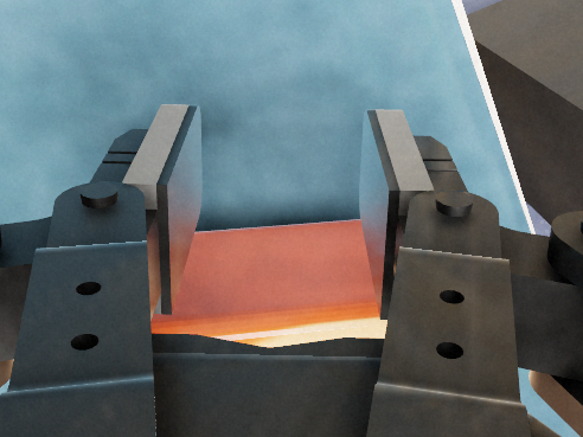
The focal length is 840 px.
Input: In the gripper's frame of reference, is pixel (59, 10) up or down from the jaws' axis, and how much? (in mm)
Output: It's 23 mm up.
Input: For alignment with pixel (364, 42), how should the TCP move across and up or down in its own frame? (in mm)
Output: It's 18 mm right and 13 mm up in the gripper's frame.
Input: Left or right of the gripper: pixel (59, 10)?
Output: Left for pixel (59, 10).
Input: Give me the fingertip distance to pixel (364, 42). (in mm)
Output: The fingertips are 45 mm from pixel (364, 42).
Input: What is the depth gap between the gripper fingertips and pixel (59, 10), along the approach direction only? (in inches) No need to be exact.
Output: 1 in more.
